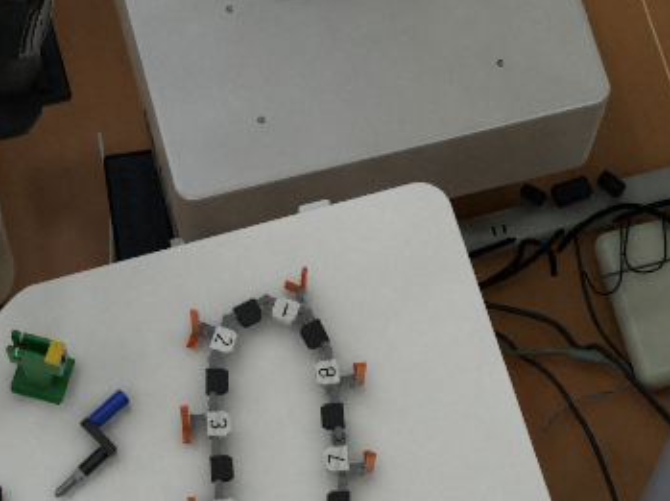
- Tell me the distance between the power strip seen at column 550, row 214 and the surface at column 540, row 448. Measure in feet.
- Best guess: 1 ft.
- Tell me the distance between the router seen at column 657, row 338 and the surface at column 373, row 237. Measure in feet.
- Best guess: 3 ft.
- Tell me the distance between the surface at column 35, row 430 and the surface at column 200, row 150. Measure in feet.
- Best guess: 2 ft.
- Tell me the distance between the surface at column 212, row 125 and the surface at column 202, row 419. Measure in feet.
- Best guess: 2 ft.
